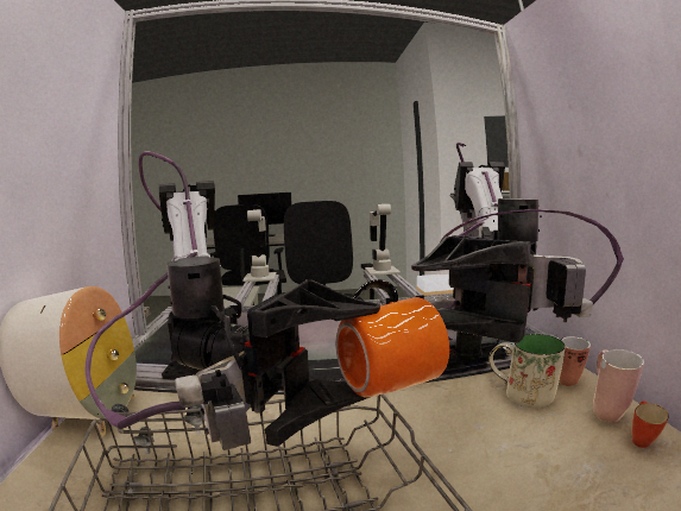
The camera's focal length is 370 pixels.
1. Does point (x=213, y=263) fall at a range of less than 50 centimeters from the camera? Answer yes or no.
Yes
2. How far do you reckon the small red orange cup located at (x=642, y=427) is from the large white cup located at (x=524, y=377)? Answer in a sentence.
The vector from the small red orange cup located at (x=642, y=427) to the large white cup located at (x=524, y=377) has a length of 24.4 centimeters.
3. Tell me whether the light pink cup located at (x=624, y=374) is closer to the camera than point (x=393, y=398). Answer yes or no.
Yes
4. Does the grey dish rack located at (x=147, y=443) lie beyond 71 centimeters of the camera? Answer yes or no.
No
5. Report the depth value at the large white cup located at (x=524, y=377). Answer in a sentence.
From the lens, the large white cup located at (x=524, y=377) is about 58.6 centimeters away.
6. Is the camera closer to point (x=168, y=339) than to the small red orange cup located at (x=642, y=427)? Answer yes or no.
No
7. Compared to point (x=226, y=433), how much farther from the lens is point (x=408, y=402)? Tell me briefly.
The extra depth of point (x=408, y=402) over point (x=226, y=433) is 41.8 centimeters.
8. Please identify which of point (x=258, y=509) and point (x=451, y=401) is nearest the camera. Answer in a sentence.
In this photo, of point (x=258, y=509) and point (x=451, y=401), the one closer to the camera is point (x=258, y=509).
